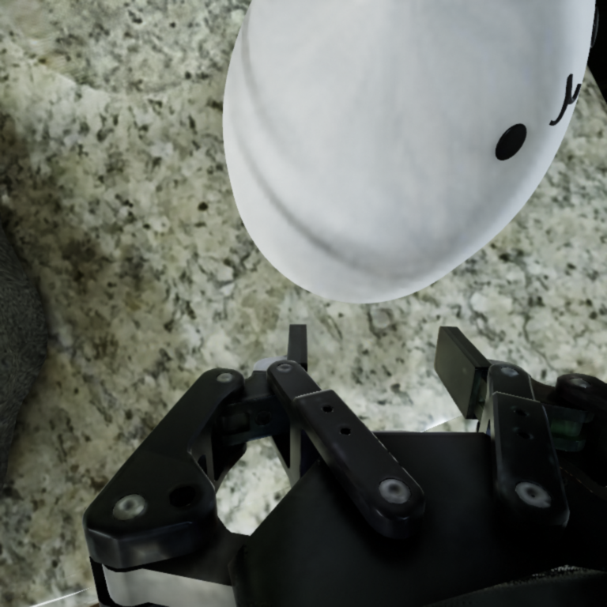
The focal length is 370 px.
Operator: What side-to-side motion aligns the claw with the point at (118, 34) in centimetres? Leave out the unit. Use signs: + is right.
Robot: -13.7
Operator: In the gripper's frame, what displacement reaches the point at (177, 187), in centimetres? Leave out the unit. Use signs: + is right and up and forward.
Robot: [-10.0, 6.4, 6.1]
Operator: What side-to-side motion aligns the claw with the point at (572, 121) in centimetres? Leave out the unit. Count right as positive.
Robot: 12.7
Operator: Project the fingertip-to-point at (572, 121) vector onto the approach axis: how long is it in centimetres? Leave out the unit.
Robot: 8.7
